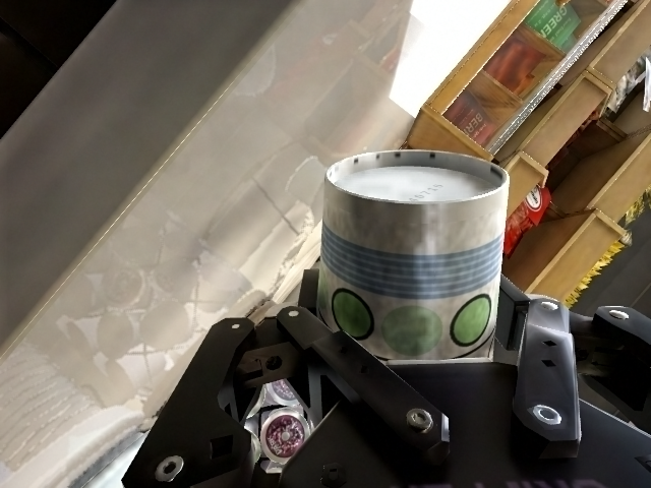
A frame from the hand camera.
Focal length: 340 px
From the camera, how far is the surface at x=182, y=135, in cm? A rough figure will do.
8
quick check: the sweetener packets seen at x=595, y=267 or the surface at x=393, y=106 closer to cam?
surface at x=393, y=106
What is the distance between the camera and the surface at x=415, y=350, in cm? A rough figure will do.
11
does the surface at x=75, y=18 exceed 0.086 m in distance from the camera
yep
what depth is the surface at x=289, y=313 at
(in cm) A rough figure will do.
12
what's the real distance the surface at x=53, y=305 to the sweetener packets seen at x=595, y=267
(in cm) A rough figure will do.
60
